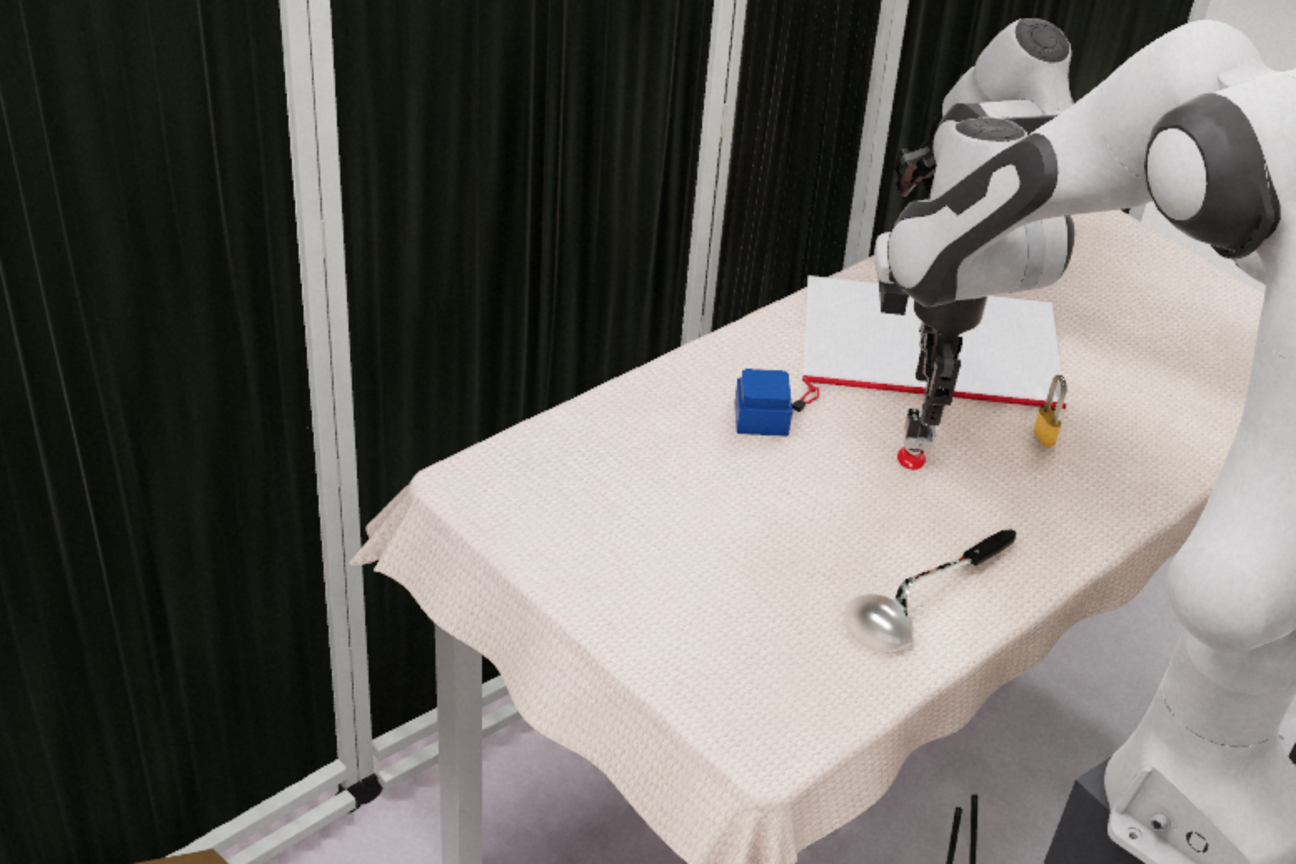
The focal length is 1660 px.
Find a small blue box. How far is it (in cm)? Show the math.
Pixel: (756, 392)
Edges: (763, 369), (763, 435)
Size in pixels = 435 − 369 = 66 px
True size ≈ 7.7 cm
Distance from the camera = focal length × true size / size in pixels = 1660 × 7.7 / 66 = 193.7 cm
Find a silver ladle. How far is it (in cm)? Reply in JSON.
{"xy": [884, 622], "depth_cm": 167.6}
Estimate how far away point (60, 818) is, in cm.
195.2
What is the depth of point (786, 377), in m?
1.908
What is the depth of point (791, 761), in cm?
156.8
